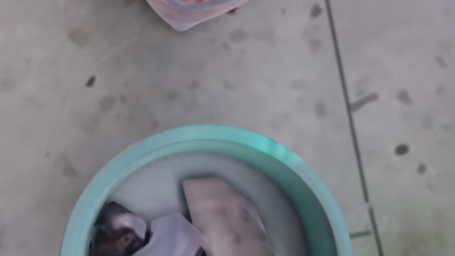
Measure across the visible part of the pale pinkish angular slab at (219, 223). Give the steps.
Physical size ≈ 7.5 cm
Opposite edges: (198, 231), (257, 211)
Size in the image = √((257 - 198)² + (231 - 211)²) = 62 px
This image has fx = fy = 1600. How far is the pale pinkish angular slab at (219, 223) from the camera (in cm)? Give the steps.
Depth = focal length · physical size / size in the image = 1600 · 7.5 / 62 = 193.5 cm
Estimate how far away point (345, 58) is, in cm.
211.2
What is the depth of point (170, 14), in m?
2.016
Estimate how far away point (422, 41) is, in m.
2.114
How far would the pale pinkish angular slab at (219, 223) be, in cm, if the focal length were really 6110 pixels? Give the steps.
Depth = focal length · physical size / size in the image = 6110 · 7.5 / 62 = 739.1 cm
